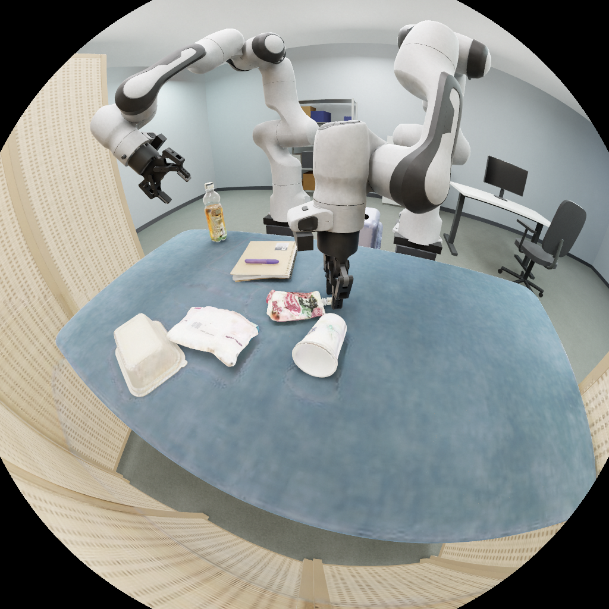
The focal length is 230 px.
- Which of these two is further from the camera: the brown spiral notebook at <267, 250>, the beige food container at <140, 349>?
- The brown spiral notebook
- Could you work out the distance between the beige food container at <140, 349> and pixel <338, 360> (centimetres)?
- 35.6 cm
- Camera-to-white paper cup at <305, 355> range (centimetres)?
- 38.8 cm
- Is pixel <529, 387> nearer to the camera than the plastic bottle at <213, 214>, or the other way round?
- Pixel <529, 387>
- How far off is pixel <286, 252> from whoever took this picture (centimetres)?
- 66.1 cm
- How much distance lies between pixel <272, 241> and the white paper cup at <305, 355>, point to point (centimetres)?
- 45.9 cm
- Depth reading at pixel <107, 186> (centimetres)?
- 66.3 cm
